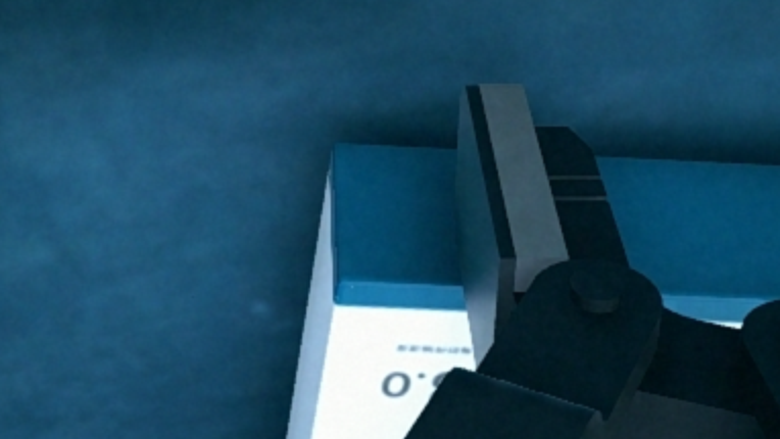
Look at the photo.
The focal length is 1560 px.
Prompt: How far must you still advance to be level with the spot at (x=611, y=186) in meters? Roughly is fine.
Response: 0.01m

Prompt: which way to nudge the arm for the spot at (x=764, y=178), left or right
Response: right

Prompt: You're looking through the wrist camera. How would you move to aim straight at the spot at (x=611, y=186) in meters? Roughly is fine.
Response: right 0.05m, then down 0.01m

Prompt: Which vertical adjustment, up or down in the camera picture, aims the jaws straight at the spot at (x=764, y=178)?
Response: down

